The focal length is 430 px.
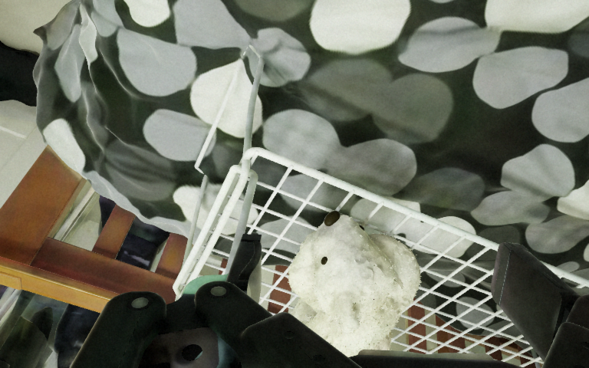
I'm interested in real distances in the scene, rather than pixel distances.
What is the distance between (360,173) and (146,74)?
0.279m

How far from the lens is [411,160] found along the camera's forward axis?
1.597ft

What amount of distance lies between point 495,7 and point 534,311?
0.318 meters

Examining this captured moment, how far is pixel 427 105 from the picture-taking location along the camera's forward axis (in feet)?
1.462

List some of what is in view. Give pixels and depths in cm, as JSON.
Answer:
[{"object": "white wire shelf rack", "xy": [256, 152], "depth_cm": 31.9}]

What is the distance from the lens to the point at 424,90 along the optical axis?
43.5cm

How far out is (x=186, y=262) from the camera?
16.54 inches

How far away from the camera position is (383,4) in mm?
372

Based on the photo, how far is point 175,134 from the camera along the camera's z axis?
0.558 metres

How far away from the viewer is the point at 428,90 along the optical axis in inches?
17.18

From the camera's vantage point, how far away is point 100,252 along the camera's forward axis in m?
0.658

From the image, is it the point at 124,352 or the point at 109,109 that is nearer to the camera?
the point at 124,352

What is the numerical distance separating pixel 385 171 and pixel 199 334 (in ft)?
1.374

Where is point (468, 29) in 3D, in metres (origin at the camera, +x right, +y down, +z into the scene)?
(0.156, -0.138, 0.381)

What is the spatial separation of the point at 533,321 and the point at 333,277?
194 mm

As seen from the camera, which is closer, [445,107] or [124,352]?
[124,352]

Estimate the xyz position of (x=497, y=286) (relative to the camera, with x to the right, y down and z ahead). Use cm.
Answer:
(7.2, 3.6, 15.2)
